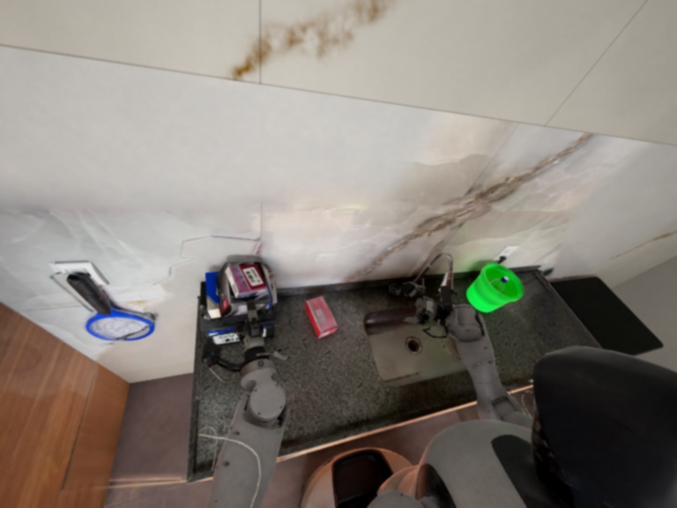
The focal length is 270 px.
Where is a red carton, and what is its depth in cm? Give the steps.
Position in the image: (320, 317)
Endpoints: (312, 298), (329, 334)
Size in pixels = √((329 − 312)² + (334 − 298)²) = 40 px
Real size ≈ 14.9 cm
Depth = focal length × real size ÷ size in pixels = 270 × 14.9 ÷ 40 = 100.6 cm
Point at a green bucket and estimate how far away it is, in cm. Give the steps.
Position in the image: (481, 287)
Endpoints: (476, 308), (513, 272)
Size in pixels = √((513 − 476)² + (308 − 272)²) = 52 px
Real size ≈ 23.8 cm
Depth = focal length × real size ÷ size in pixels = 270 × 23.8 ÷ 52 = 123.6 cm
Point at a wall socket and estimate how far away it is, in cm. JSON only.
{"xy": [67, 268], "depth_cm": 70.8}
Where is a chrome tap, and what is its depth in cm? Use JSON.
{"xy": [447, 281], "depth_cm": 94.7}
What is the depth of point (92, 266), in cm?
72.3
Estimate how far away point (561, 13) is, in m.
0.501
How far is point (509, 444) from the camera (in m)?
0.501
